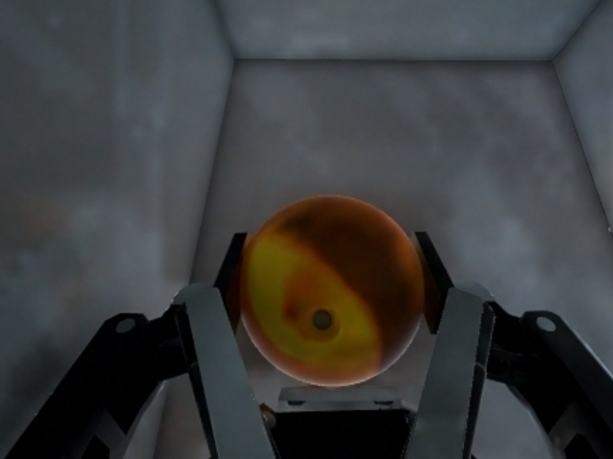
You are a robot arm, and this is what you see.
(1) Find the distance between the surface at column 241, row 326 and the surface at column 488, row 66. (in millimetres) Answer in a sentence.
Solution: The distance separating the surface at column 241, row 326 and the surface at column 488, row 66 is roughly 241 mm.
(2) Distance of the orange toy food at pixel column 322, row 317 from camera < 90 mm?
Solution: No.
(3) Length of the straight line joining the surface at column 204, row 232 and the orange toy food at pixel column 322, row 317? (in millimetres) Answer in a sentence.
Solution: The surface at column 204, row 232 and the orange toy food at pixel column 322, row 317 sit about 108 mm from each other.
(4) In this picture, how far from the camera is the surface at column 340, row 41? (in millimetres) Answer in a sentence.
Solution: The range from the camera to the surface at column 340, row 41 is 207 mm.
(5) Estimate the camera's range to the surface at column 516, row 382. (in millimetres) Answer in a sentence.
Solution: The camera is separated from the surface at column 516, row 382 by 99 mm.
